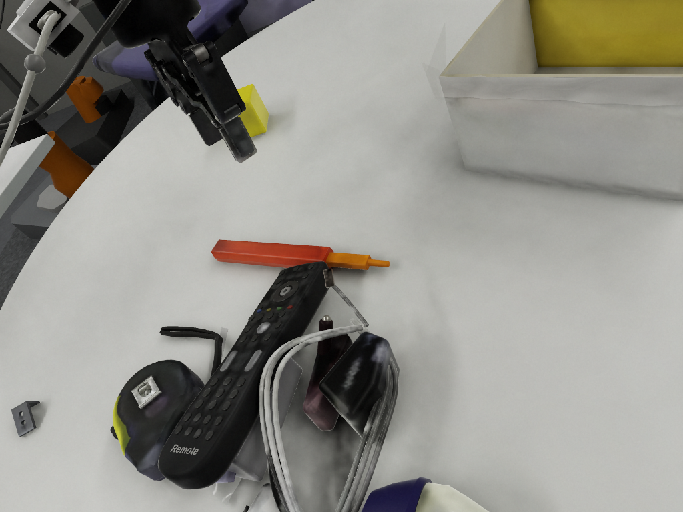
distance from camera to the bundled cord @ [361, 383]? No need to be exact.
roughly 28 centimeters

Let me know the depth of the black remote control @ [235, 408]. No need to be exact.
roughly 29 centimeters

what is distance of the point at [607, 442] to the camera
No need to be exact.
roughly 26 centimeters

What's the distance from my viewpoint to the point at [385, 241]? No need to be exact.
roughly 42 centimeters

